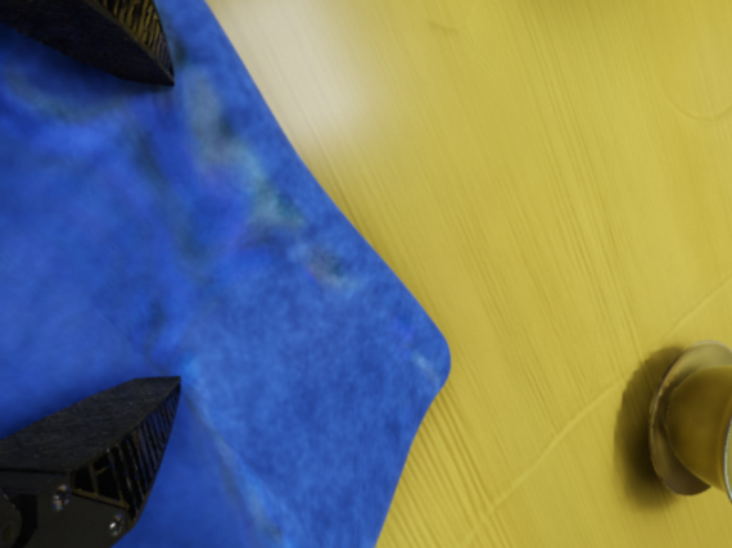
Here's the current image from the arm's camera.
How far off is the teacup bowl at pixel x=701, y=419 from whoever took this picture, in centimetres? 31.1 cm
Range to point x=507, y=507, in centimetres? 30.5 cm
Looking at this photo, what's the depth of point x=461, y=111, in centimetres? 27.1 cm
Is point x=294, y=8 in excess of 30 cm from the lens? No
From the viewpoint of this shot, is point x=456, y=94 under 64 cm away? Yes
